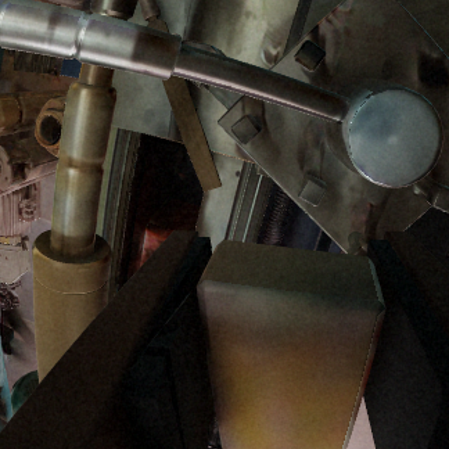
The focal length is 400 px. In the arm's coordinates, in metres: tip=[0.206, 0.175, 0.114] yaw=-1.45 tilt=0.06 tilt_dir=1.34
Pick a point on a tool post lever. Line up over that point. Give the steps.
Tool post lever: at (402, 146)
Going straight down, the gripper lands at: (300, 157)
Offset right in the picture ≈ 0.041 m
Offset up in the picture ≈ 0.016 m
Picture right, in the arm's axes = (cos(yaw), sin(yaw)) = (cos(-1.45), sin(-1.45)) = (0.121, -0.993)
Picture up, in the arm's axes = (-sin(yaw), cos(yaw)) = (0.993, 0.121)
Move = offset right * picture right + offset up * picture up = 0.041 * (0.121, -0.993) + 0.016 * (0.993, 0.121) = (0.021, -0.039) m
Goal = tip + move = (0.206, 0.175) + (0.021, -0.039) = (0.227, 0.136) m
Length of the move = sqrt(0.021^2 + (-0.039)^2) = 0.044 m
Lined up already (within 0.02 m)? 0.044 >= 0.02, so no
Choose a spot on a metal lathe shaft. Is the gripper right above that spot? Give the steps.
Metal lathe shaft: at (78, 223)
Going straight down, the gripper lands at: (300, 157)
Offset right in the picture ≈ -0.162 m
Offset up in the picture ≈ -0.052 m
Picture right, in the arm's axes = (cos(yaw), sin(yaw)) = (cos(-1.45), sin(-1.45)) = (0.121, -0.993)
Picture up, in the arm's axes = (-sin(yaw), cos(yaw)) = (0.993, 0.121)
Move = offset right * picture right + offset up * picture up = -0.162 * (0.121, -0.993) + (-0.052) * (0.993, 0.121) = (-0.071, 0.155) m
Goal = tip + move = (0.206, 0.175) + (-0.071, 0.155) = (0.135, 0.330) m
Length of the move = sqrt((-0.071)^2 + 0.155^2) = 0.170 m
Lined up (within 0.02 m)? 0.170 >= 0.02, so no
